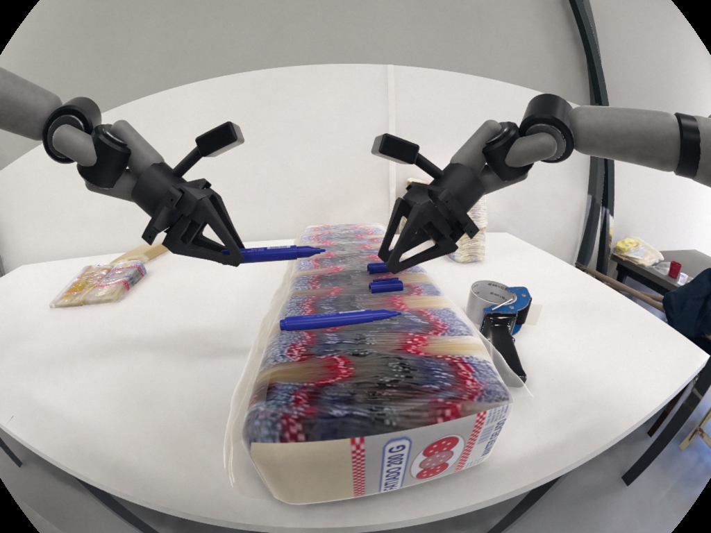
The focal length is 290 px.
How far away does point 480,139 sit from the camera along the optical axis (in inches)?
10.68

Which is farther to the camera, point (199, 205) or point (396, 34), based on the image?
point (396, 34)

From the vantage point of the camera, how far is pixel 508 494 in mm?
185

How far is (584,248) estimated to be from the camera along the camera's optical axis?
3.573 ft

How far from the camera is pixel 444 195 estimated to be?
26.6cm

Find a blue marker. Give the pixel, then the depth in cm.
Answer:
(285, 323), 26.7 cm

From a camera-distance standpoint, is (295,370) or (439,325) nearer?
(295,370)

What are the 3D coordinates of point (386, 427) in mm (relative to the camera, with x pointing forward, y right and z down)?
(168, 21, 107)

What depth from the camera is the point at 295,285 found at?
0.386 metres

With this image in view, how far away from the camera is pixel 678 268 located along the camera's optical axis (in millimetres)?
751

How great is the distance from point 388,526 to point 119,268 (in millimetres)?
918

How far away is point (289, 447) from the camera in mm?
154

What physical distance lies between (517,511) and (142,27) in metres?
2.150

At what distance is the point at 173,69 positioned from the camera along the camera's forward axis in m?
0.735

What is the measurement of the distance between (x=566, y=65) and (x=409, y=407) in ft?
4.982

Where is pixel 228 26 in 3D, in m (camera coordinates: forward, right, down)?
(0.704, -0.465, -0.875)

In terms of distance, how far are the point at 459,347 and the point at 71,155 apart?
41.7cm

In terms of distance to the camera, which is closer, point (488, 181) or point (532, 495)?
point (488, 181)
